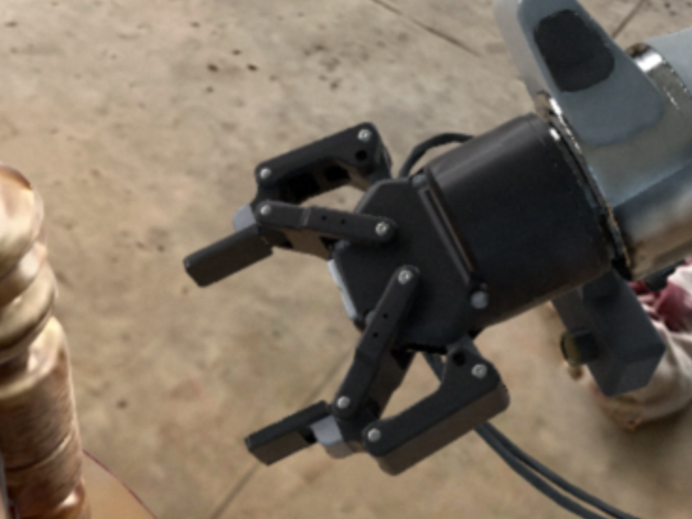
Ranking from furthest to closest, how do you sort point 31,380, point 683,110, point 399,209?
point 31,380 → point 399,209 → point 683,110

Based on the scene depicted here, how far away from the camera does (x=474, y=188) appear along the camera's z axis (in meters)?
0.468

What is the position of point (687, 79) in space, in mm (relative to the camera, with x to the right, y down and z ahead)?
(129, -68, 458)

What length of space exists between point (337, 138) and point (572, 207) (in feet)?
0.382

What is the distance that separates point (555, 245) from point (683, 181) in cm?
5.3

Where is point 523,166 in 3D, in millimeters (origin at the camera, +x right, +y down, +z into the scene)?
(69, -36, 467)

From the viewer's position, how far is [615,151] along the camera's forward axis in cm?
45.5

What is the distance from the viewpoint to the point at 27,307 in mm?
524

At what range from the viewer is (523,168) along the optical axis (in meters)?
0.467

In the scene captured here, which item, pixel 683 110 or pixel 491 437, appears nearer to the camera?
pixel 683 110

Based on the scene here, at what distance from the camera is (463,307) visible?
477 millimetres

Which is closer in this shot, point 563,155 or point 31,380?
point 563,155

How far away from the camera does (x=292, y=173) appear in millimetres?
528

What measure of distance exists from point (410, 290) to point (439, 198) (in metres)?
0.039

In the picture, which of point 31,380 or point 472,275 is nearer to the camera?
point 472,275

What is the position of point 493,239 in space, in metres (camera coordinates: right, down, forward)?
(0.057, -0.008, 0.465)

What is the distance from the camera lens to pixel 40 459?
61.5 cm

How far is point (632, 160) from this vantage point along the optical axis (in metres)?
0.454

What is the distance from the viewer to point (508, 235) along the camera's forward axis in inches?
18.29

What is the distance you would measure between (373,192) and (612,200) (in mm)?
105

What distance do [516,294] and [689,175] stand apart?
0.259 feet

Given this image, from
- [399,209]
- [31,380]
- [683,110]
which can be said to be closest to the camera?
[683,110]

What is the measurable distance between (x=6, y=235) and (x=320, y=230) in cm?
13.1
